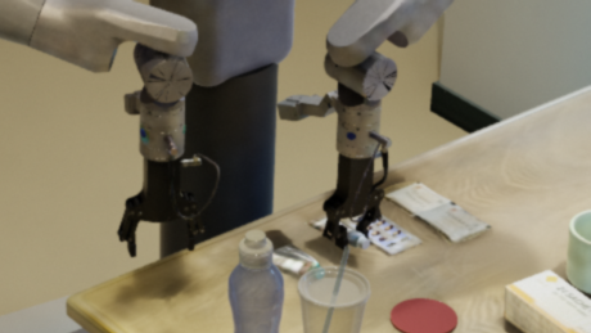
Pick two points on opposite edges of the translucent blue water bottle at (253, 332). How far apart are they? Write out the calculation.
Physical size ≈ 5.5 cm
Edge pixels: (233, 332), (278, 332)
Apparent size = 278 - 233 = 45 px
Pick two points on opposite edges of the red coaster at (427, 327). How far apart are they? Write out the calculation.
Physical size ≈ 8.8 cm
Edge pixels: (390, 318), (457, 318)
Apparent size = 457 - 390 = 67 px
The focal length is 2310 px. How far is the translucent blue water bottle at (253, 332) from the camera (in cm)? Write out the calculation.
Distance from the camera = focal length × physical size / apparent size = 2310 × 5.5 / 45 = 282.3 cm
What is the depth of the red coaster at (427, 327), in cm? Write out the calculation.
Distance from the camera = focal length × physical size / apparent size = 2310 × 8.8 / 67 = 303.4 cm
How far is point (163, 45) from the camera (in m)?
2.809
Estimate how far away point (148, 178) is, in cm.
292.5
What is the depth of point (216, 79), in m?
3.231
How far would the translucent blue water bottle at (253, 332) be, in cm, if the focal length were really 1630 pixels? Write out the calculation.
Distance from the camera = focal length × physical size / apparent size = 1630 × 5.5 / 45 = 199.2 cm
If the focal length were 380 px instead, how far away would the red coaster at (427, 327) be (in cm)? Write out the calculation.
Distance from the camera = focal length × physical size / apparent size = 380 × 8.8 / 67 = 49.9 cm
